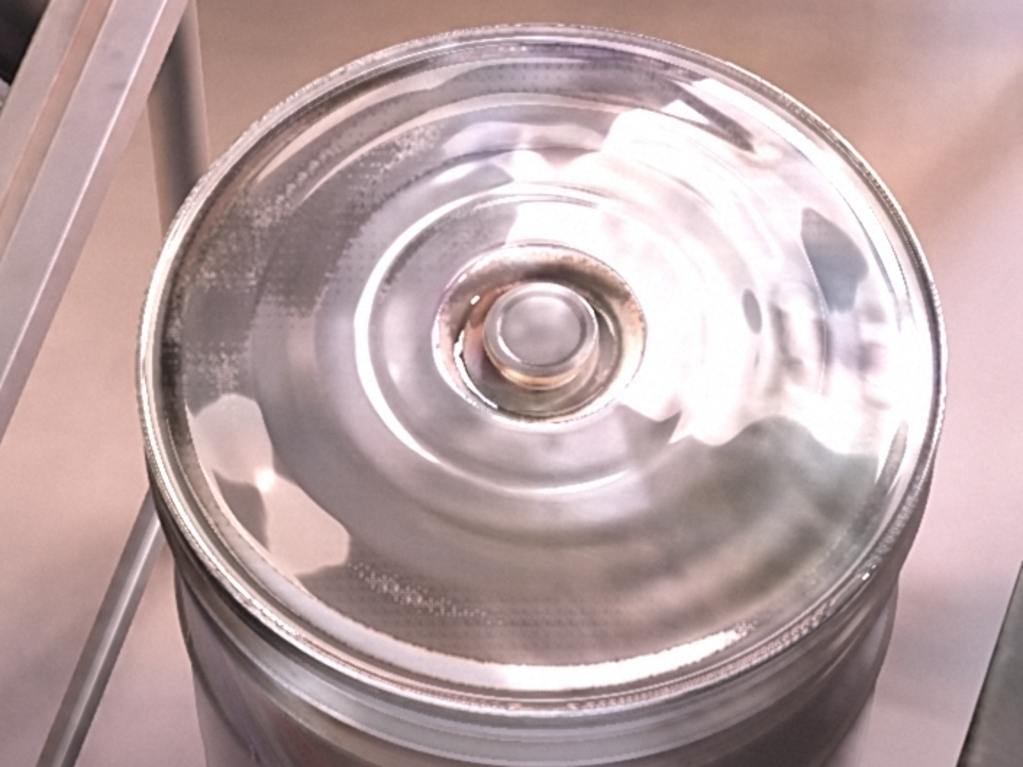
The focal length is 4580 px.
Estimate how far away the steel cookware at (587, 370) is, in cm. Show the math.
Real size: about 46.8 cm
Endpoints: (135, 370), (947, 370)
Size in pixels = 947 - 135 = 812 px
Depth = focal length * real size / size in pixels = 4580 * 46.8 / 812 = 264.0 cm
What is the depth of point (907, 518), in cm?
258.8
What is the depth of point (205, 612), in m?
2.702
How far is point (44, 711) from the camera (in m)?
3.410
